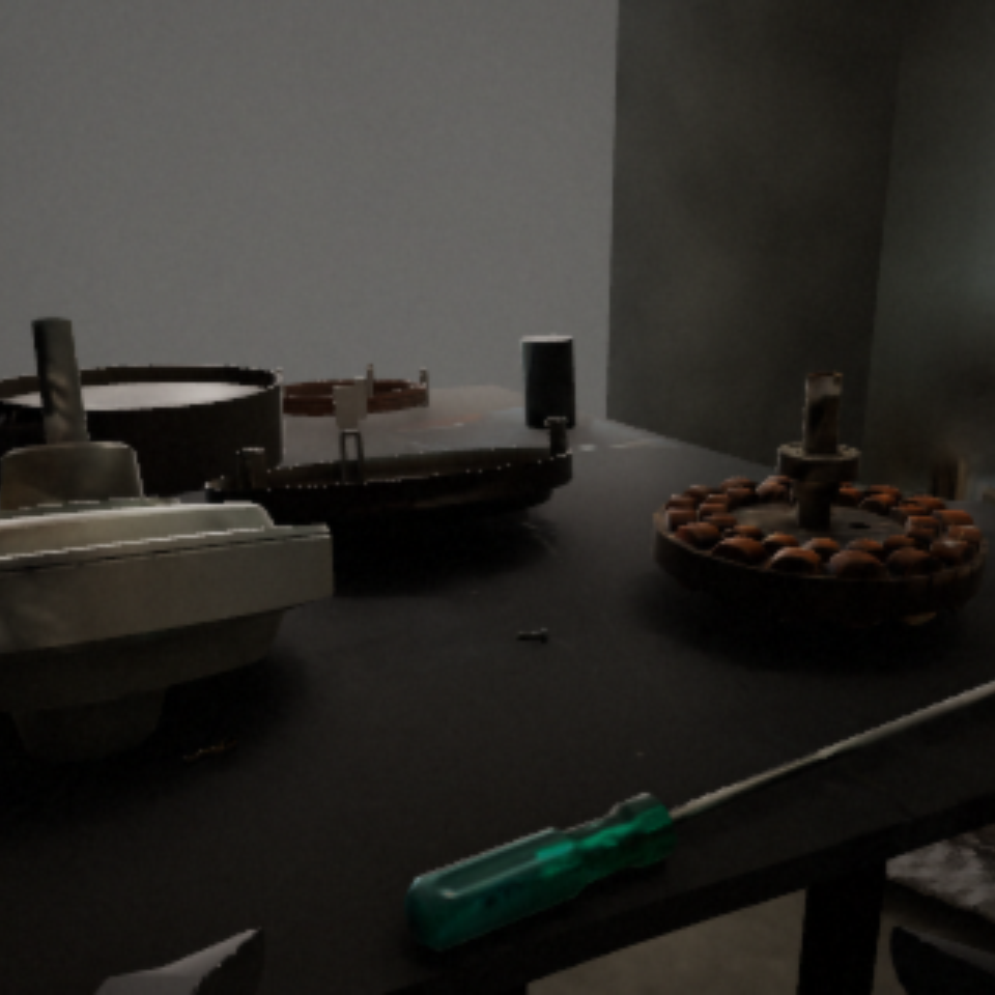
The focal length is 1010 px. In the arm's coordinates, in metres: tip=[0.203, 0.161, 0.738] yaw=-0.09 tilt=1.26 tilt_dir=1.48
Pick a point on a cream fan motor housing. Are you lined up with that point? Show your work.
Cream fan motor housing: at (32, 632)
Spot straight below the gripper: below the image
Error right in the image ≈ -0.139 m
Error up in the image ≈ 0.110 m
Image right, in the arm's axes = (cos(yaw), sin(yaw)) = (cos(-0.09), sin(-0.09)) = (0.996, -0.090)
Image up, in the arm's axes = (-sin(yaw), cos(yaw)) = (0.090, 0.996)
Move = error right * image right + error up * image up = -0.139 * (0.996, -0.090) + 0.110 * (0.090, 0.996) = (-0.129, 0.122) m
Goal = tip + move = (0.203, 0.161) + (-0.129, 0.122) = (0.074, 0.283) m
Length of the move = sqrt((-0.129)^2 + 0.122^2) = 0.178 m
Lined up (within 0.02 m)? 0.178 >= 0.02, so no
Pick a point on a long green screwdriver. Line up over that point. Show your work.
Long green screwdriver: at (527, 887)
Spot straight below the gripper: below the image
Error right in the image ≈ -0.005 m
Error up in the image ≈ 0.075 m
Image right, in the arm's axes = (cos(yaw), sin(yaw)) = (cos(-0.09), sin(-0.09)) = (0.996, -0.090)
Image up, in the arm's axes = (-sin(yaw), cos(yaw)) = (0.090, 0.996)
Move = error right * image right + error up * image up = -0.005 * (0.996, -0.090) + 0.075 * (0.090, 0.996) = (0.002, 0.075) m
Goal = tip + move = (0.203, 0.161) + (0.002, 0.075) = (0.205, 0.236) m
Length of the move = sqrt(0.002^2 + 0.075^2) = 0.075 m
Lined up already (within 0.02 m)? 0.075 >= 0.02, so no
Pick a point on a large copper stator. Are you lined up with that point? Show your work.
Large copper stator: at (822, 520)
Spot straight below the gripper: below the image
Error right in the image ≈ 0.139 m
Error up in the image ≈ 0.289 m
Image right, in the arm's axes = (cos(yaw), sin(yaw)) = (cos(-0.09), sin(-0.09)) = (0.996, -0.090)
Image up, in the arm's axes = (-sin(yaw), cos(yaw)) = (0.090, 0.996)
Move = error right * image right + error up * image up = 0.139 * (0.996, -0.090) + 0.289 * (0.090, 0.996) = (0.164, 0.275) m
Goal = tip + move = (0.203, 0.161) + (0.164, 0.275) = (0.367, 0.436) m
Length of the move = sqrt(0.164^2 + 0.275^2) = 0.320 m
Lined up (within 0.02 m)? 0.320 >= 0.02, so no
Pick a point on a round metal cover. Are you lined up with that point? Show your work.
Round metal cover: at (474, 486)
Spot straight below the gripper: below the image
Error right in the image ≈ -0.020 m
Error up in the image ≈ 0.323 m
Image right, in the arm's axes = (cos(yaw), sin(yaw)) = (cos(-0.09), sin(-0.09)) = (0.996, -0.090)
Image up, in the arm's axes = (-sin(yaw), cos(yaw)) = (0.090, 0.996)
Move = error right * image right + error up * image up = -0.020 * (0.996, -0.090) + 0.323 * (0.090, 0.996) = (0.009, 0.324) m
Goal = tip + move = (0.203, 0.161) + (0.009, 0.324) = (0.212, 0.485) m
Length of the move = sqrt(0.009^2 + 0.324^2) = 0.324 m
Lined up (within 0.02 m)? 0.324 >= 0.02, so no
